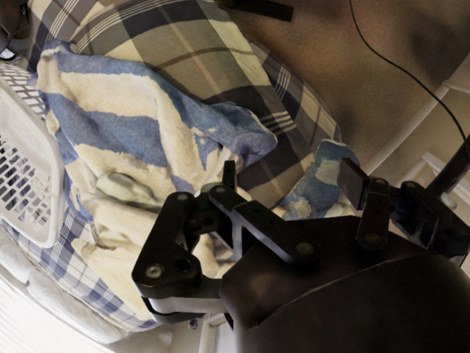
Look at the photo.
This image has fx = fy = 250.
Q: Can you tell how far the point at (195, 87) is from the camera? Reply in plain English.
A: The z-distance from the camera to the point at (195, 87) is 35.7 centimeters.
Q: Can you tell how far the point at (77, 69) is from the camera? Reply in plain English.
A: The z-distance from the camera to the point at (77, 69) is 32.5 centimeters.
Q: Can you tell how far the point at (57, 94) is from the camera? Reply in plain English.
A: The z-distance from the camera to the point at (57, 94) is 31.7 centimeters.
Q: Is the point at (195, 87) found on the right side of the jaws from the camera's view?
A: no
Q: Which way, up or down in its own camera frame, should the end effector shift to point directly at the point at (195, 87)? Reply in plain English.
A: To point straight at the point at (195, 87), the robot's hand shifts in its camera picture up.
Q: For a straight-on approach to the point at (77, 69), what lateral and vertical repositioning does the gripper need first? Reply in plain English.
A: Depth aside, aligning with the point at (77, 69) needs a move of 30.2 centimeters to the left and 8.5 centimeters up.
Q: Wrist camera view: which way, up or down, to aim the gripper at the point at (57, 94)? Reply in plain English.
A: For the jaws to point directly at the point at (57, 94), the camera frame direction is up.
